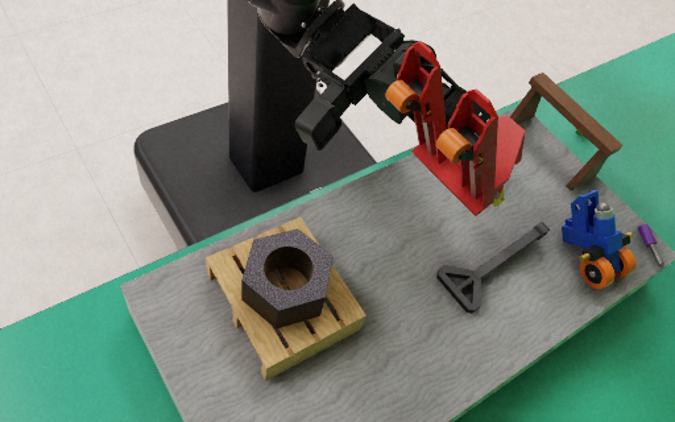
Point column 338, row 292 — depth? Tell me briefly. Somewhere near 25.1 inches.
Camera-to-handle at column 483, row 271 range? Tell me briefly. About 27.7 inches.
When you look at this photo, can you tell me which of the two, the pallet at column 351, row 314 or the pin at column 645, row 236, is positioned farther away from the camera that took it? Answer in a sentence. The pin is deeper.
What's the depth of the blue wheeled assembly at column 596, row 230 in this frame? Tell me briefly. Depth: 28.0 inches.
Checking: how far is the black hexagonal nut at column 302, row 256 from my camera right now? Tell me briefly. Roughly 24.2 inches.
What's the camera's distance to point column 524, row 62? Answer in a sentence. Its depth is about 94.6 inches.
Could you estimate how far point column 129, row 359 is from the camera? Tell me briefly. 26.8 inches.
